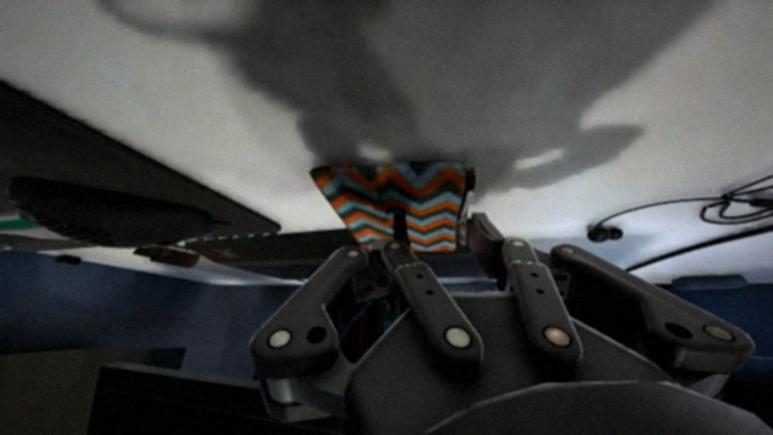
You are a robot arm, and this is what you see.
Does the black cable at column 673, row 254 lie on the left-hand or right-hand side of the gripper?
right

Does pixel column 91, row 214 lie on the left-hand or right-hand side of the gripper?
left

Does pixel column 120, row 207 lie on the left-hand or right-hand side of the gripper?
left

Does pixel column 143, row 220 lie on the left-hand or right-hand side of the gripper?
left

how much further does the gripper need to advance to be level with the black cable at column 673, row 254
6.8 centimetres

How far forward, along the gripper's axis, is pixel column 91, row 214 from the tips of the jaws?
1.3 centimetres

